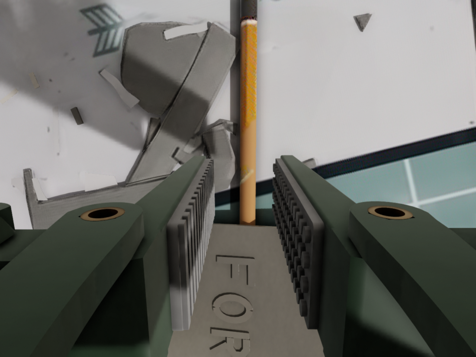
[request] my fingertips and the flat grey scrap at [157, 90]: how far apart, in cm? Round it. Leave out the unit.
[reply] 7
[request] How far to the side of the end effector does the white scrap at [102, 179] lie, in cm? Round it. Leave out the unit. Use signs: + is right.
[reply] -7
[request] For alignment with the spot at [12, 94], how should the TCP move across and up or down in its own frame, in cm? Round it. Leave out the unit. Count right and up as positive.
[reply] [-11, 3]
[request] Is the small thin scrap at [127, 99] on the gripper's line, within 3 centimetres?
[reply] nope
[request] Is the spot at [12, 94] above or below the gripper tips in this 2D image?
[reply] above
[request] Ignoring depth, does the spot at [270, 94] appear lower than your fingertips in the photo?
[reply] nope
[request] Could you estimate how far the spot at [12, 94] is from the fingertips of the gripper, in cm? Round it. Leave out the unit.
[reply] 13
